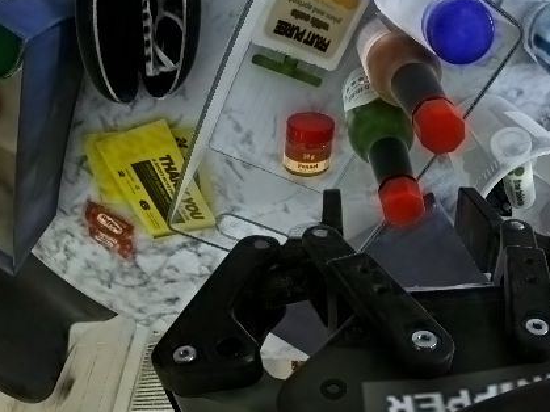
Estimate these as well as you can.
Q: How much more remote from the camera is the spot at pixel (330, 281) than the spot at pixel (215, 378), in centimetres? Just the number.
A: 2.6
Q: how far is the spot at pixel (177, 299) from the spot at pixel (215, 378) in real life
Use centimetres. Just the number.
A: 52.7
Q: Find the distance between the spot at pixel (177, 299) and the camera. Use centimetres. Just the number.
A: 56.9
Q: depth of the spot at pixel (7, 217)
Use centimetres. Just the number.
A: 43.1
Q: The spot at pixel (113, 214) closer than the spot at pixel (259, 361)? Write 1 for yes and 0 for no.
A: 0
